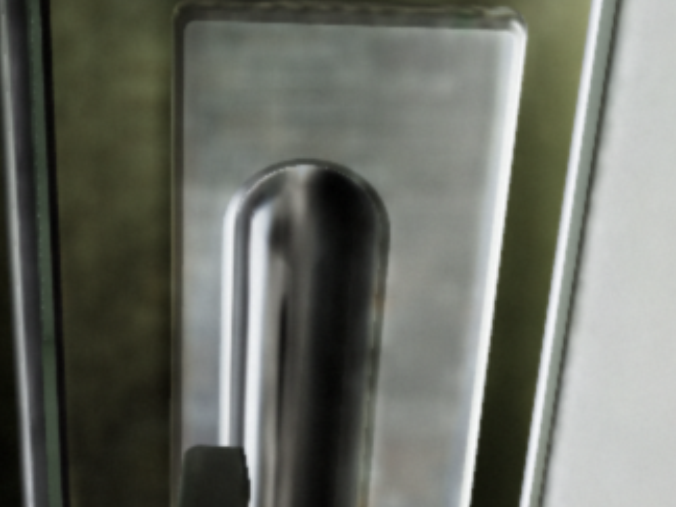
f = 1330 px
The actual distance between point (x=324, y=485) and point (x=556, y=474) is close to four centimetres.
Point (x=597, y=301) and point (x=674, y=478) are four centimetres apart.
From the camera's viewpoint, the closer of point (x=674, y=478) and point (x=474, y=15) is point (x=474, y=15).
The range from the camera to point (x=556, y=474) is twenty-five centimetres.
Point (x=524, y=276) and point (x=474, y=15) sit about five centimetres from each other.
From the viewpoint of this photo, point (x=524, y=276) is twenty-two centimetres away.
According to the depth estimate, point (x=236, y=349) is twenty-three centimetres from the camera.
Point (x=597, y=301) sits twenty-three centimetres from the camera.
